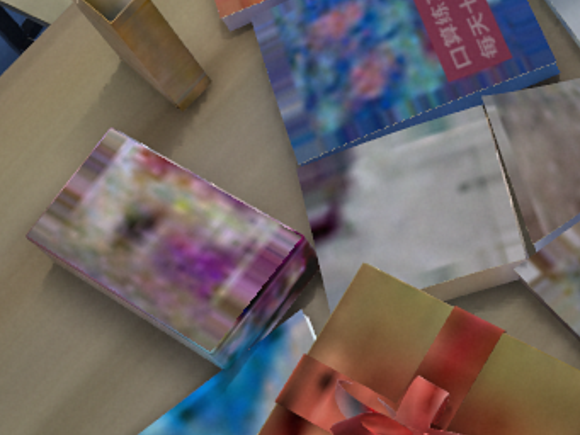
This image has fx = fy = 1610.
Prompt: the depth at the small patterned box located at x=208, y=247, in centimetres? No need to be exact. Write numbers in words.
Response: one hundred twenty-four centimetres

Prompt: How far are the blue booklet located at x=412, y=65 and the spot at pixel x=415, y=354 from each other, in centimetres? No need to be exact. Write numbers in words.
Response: twenty-nine centimetres

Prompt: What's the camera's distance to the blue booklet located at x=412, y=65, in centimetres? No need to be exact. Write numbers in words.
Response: one hundred twenty-eight centimetres

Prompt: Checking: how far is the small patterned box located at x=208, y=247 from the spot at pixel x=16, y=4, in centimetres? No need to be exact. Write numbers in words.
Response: sixty-nine centimetres

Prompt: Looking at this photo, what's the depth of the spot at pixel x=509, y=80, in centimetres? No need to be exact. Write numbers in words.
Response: one hundred twenty-six centimetres

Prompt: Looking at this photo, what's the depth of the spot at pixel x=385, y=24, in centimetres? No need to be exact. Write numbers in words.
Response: one hundred thirty centimetres

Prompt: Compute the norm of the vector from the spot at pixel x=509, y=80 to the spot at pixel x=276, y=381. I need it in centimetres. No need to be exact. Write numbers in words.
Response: thirty centimetres

